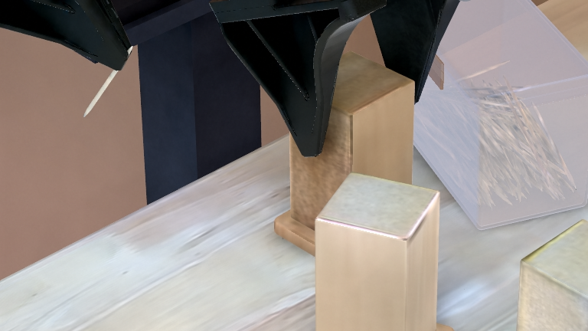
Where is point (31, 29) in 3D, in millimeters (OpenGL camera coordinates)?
(-113, 59, -963)

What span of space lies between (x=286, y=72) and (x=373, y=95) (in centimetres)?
4.9

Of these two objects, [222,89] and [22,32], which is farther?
[222,89]

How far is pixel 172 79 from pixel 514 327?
37.0cm

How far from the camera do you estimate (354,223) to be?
37.60 inches

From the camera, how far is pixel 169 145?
1365 mm

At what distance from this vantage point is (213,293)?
1057 millimetres

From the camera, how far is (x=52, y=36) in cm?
96.5

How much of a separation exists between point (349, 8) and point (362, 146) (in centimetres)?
11.7

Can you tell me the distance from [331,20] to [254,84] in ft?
1.247

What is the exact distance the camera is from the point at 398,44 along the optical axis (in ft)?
3.493

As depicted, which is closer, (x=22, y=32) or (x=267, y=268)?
(x=22, y=32)

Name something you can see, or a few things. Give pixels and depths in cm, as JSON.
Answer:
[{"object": "pale toothpick", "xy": [114, 71], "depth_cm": 97.8}, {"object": "wooden holder", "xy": [288, 228], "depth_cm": 108.7}]

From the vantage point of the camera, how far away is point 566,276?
922 mm

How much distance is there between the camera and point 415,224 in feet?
3.132

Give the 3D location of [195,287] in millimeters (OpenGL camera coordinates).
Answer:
(-47, -58, -1061)

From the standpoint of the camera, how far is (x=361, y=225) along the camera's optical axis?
95.4 cm

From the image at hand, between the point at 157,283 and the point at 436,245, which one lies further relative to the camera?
the point at 157,283
